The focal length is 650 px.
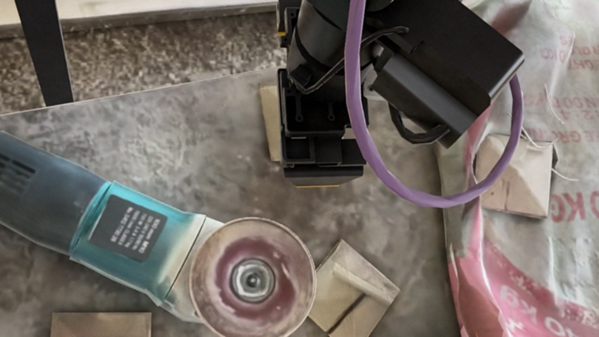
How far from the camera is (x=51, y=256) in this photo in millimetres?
490

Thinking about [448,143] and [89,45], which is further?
[89,45]

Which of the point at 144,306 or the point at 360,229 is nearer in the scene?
the point at 144,306

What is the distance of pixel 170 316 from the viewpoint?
0.50m

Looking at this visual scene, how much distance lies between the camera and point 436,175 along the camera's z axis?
0.59 meters

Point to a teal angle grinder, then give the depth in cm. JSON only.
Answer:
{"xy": [218, 262], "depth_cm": 42.8}

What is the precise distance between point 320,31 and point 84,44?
3.618 ft

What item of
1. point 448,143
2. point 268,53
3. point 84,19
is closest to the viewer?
point 448,143

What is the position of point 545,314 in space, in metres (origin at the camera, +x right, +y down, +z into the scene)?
(0.219, 0.130, 0.578)

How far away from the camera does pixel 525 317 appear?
0.57 meters

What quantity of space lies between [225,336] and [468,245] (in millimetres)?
229

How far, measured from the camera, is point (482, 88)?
33.5 cm

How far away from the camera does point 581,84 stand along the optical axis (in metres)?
0.66

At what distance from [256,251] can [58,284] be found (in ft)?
0.53

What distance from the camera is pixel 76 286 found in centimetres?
48.8

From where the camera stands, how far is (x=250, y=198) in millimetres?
542

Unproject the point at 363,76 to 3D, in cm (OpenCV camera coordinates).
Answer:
(4.3, -6.2, 43.5)

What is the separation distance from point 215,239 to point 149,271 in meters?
0.06
